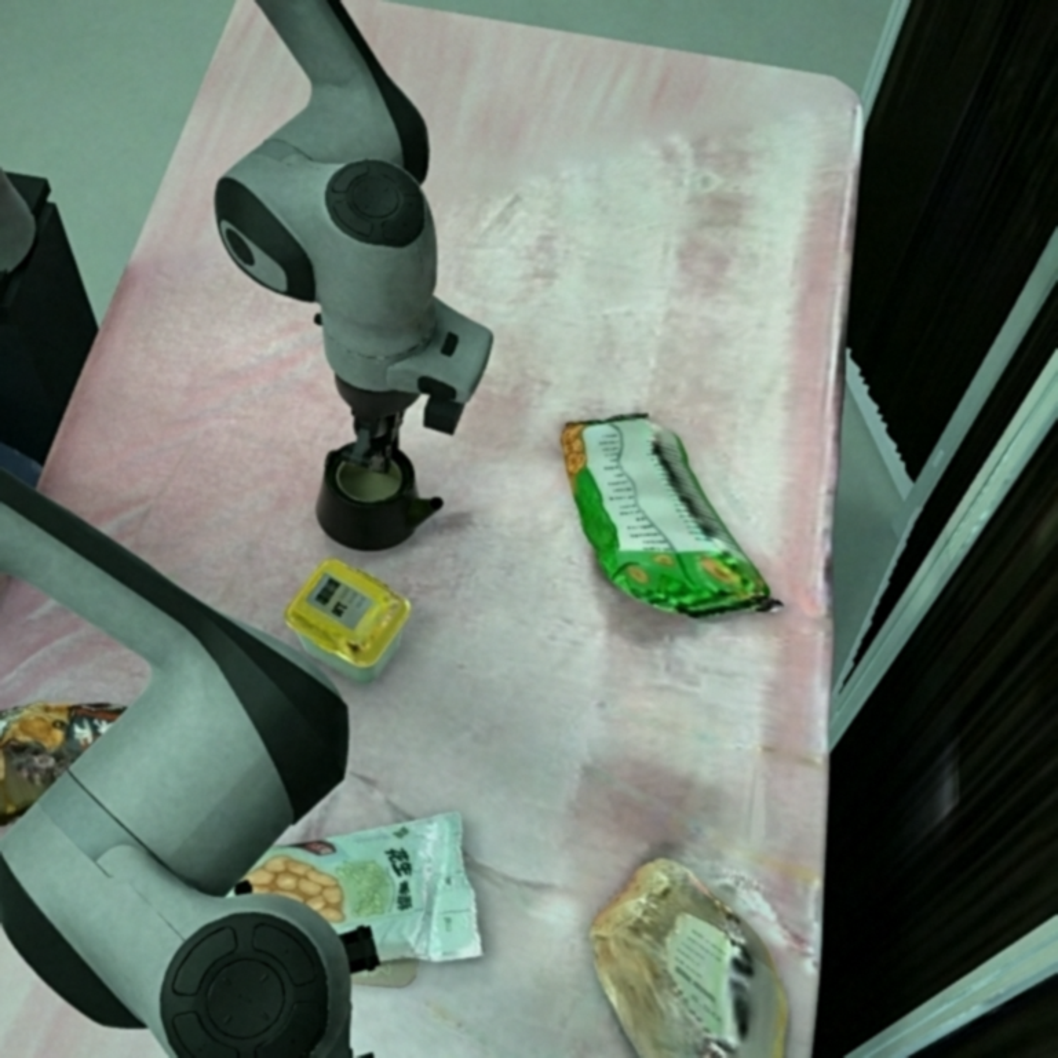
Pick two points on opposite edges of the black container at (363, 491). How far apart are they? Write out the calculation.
Real size ≈ 10.5 cm
Edges: (327, 452), (407, 539)
Size in pixels = √((407 − 327)² + (539 − 452)²) = 118 px
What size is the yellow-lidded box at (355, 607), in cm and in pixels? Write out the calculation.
Real size ≈ 8.7 cm
Edges: (321, 659), (375, 578)
Size in pixels = √((375 − 321)² + (659 − 578)²) = 97 px
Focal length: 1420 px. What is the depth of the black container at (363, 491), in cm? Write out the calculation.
Depth = focal length × real size / size in pixels = 1420 × 10.5 / 118 = 126.4 cm
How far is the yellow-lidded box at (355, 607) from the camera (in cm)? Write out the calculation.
Depth = focal length × real size / size in pixels = 1420 × 8.7 / 97 = 127.4 cm
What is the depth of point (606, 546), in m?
1.288
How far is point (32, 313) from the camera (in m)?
1.463
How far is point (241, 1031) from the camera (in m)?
0.585
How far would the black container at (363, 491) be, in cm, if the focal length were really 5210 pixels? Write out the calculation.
Depth = focal length × real size / size in pixels = 5210 × 10.5 / 118 = 463.6 cm
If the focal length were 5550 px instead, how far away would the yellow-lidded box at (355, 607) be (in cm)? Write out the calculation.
Depth = focal length × real size / size in pixels = 5550 × 8.7 / 97 = 497.8 cm
